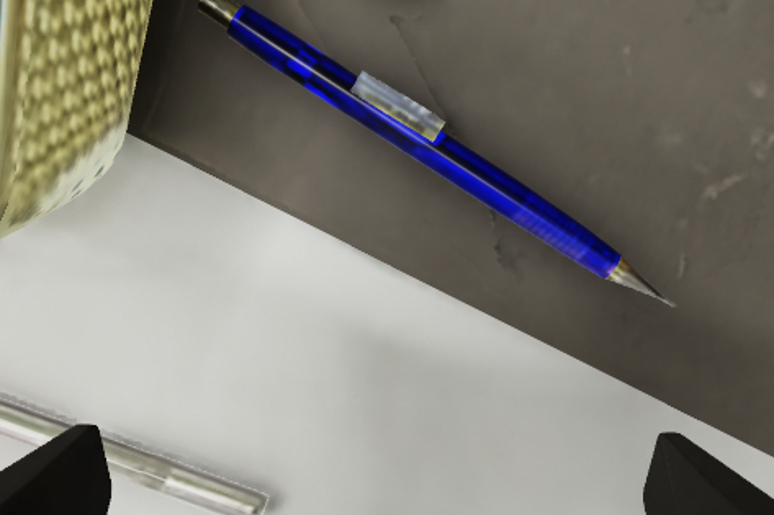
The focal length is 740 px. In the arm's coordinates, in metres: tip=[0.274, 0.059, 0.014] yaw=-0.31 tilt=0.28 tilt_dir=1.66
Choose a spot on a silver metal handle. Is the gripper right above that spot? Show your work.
Silver metal handle: pixel (133, 470)
Going straight down, the gripper lands at: (427, 277)
Offset right in the picture ≈ -0.084 m
Offset up in the picture ≈ -0.062 m
Picture right, in the arm's axes = (cos(yaw), sin(yaw)) = (cos(-0.31), sin(-0.31)) = (0.952, -0.305)
Picture up, in the arm's axes = (-sin(yaw), cos(yaw)) = (0.305, 0.952)
Move = offset right * picture right + offset up * picture up = -0.084 * (0.952, -0.305) + (-0.062) * (0.305, 0.952) = (-0.099, -0.033) m
New position = tip + move = (0.274, 0.059) + (-0.099, -0.033) = (0.175, 0.026) m
Distance to move = sqrt((-0.099)^2 + (-0.033)^2) = 0.104 m
Lined up (within 0.02 m)? 0.104 >= 0.02, so no
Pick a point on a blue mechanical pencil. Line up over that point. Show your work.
Blue mechanical pencil: pixel (418, 143)
Going straight down, the gripper lands at: (427, 277)
Offset right in the picture ≈ -0.003 m
Offset up in the picture ≈ 0.038 m
Picture right, in the arm's axes = (cos(yaw), sin(yaw)) = (cos(-0.31), sin(-0.31)) = (0.952, -0.305)
Picture up, in the arm's axes = (-sin(yaw), cos(yaw)) = (0.305, 0.952)
Move = offset right * picture right + offset up * picture up = -0.003 * (0.952, -0.305) + 0.038 * (0.305, 0.952) = (0.009, 0.037) m
New position = tip + move = (0.274, 0.059) + (0.009, 0.037) = (0.283, 0.096) m
Distance to move = sqrt(0.009^2 + 0.037^2) = 0.038 m
Lined up before moving (within 0.02 m)? 0.038 >= 0.02, so no
